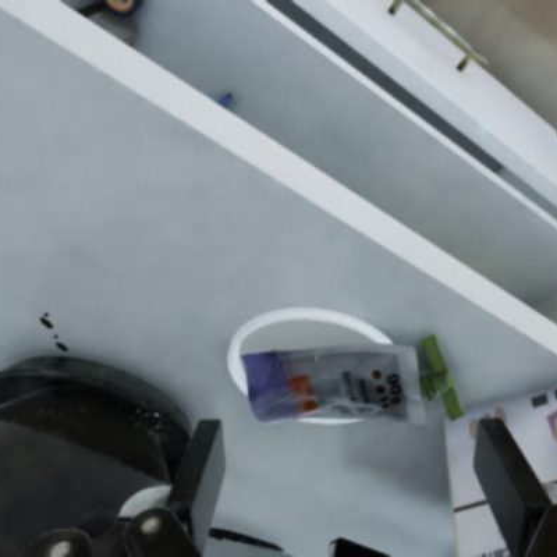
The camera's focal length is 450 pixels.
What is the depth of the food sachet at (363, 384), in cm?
28.2
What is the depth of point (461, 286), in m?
0.26
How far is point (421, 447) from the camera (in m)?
0.36
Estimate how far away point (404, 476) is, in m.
0.40
